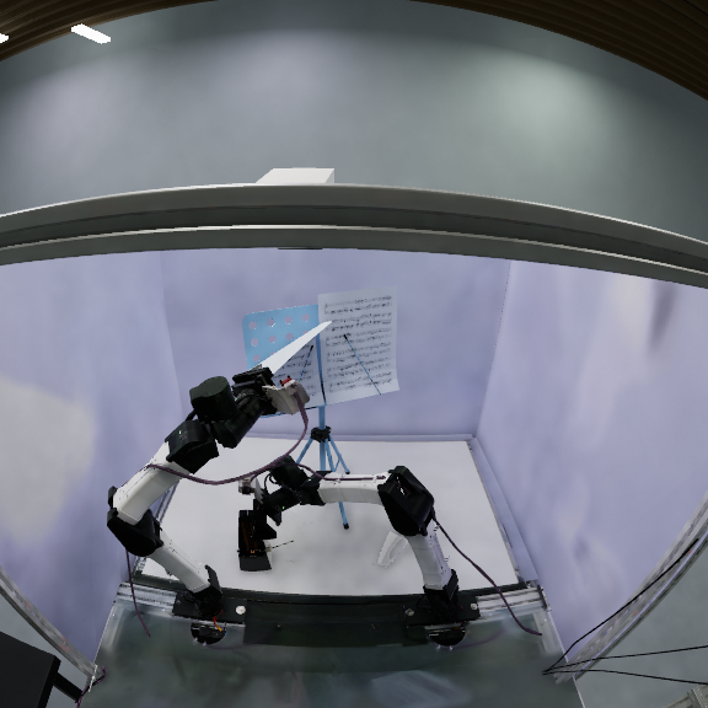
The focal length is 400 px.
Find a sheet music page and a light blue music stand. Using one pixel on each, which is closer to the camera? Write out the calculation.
Sheet music page: at (365, 327), depth ≈ 102.4 cm
Light blue music stand: at (262, 316), depth ≈ 90.6 cm
Compare the depths: 90.6 < 102.4
Closer: light blue music stand
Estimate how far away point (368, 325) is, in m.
1.024
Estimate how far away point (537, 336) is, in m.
1.148
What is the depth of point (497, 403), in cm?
145.4
